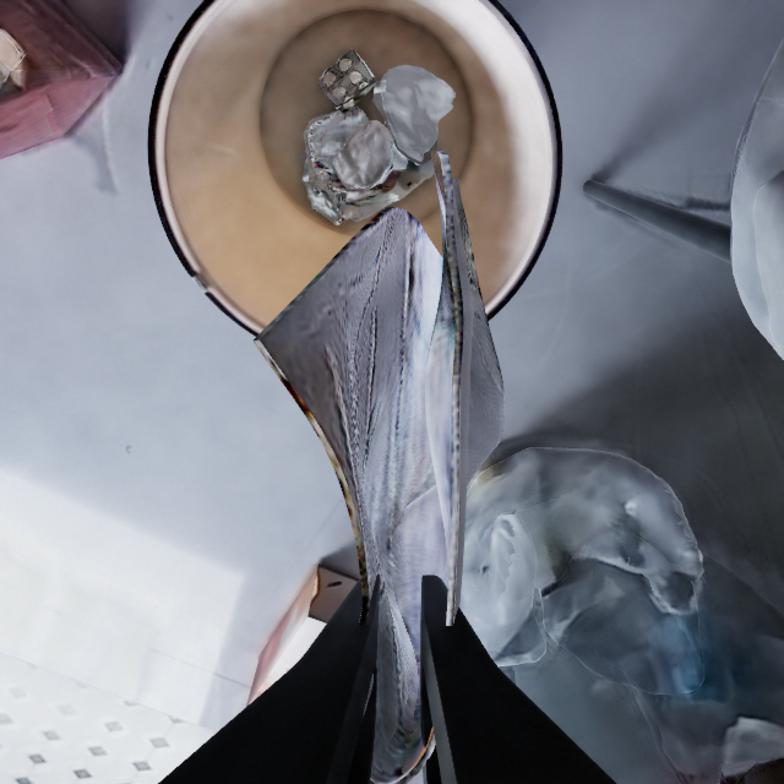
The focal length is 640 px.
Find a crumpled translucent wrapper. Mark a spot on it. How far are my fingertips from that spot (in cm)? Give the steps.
Where the fingertips would meet: at (401, 602), depth ≈ 11.4 cm
Crumpled translucent wrapper: at (408, 123), depth ≈ 55.8 cm
Forward = object depth - fingertip depth = 55.8 - 11.4 = 44.4 cm
Right of the fingertips ≈ 1.3 cm
Down from the fingertips ≈ -27.3 cm
Total distance = √(forward² + right² + down²) = √(44.4² + 1.3² + (-27.3)²) = 52.1 cm
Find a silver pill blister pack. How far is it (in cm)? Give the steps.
Position in the image: (335, 79)
Opposite edges: (327, 97), (366, 65)
Apparent size = √((366 - 327)² + (97 - 65)²) = 50 px
Physical size ≈ 4.2 cm
Depth = focal length × physical size / apparent size = 640 × 4.2 / 50 = 53.8 cm
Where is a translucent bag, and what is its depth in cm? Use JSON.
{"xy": [658, 626], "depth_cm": 78.6}
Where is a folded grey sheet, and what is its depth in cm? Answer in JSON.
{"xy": [387, 380], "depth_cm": 13.5}
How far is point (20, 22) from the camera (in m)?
0.580
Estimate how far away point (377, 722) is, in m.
0.101
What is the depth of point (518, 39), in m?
0.346
